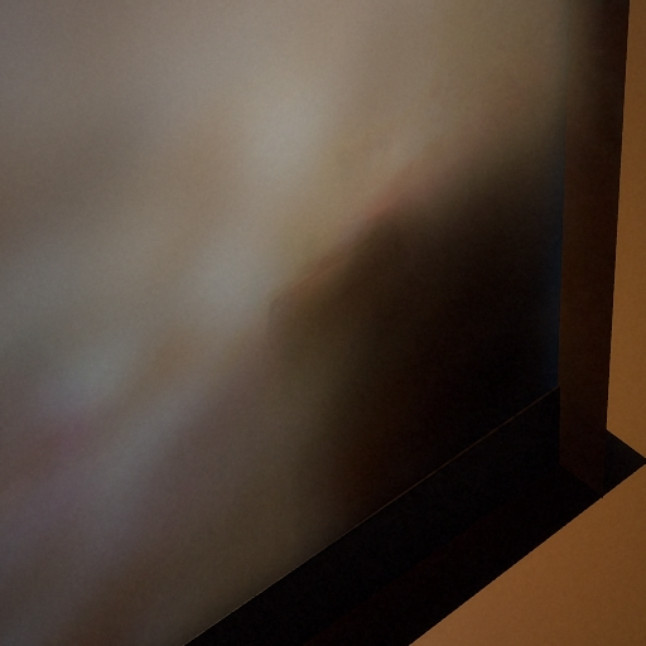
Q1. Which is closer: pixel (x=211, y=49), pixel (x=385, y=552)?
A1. It looks like pixel (x=211, y=49) is nearer.

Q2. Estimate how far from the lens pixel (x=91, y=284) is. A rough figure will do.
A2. Around 2.9 m.

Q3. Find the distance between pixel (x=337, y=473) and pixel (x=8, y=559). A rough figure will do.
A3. Estimated: 0.6 m.

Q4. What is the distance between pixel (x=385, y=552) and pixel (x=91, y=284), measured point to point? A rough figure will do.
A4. ~1.0 m

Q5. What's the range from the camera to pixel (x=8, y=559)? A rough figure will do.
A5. It's about 3.1 m away.

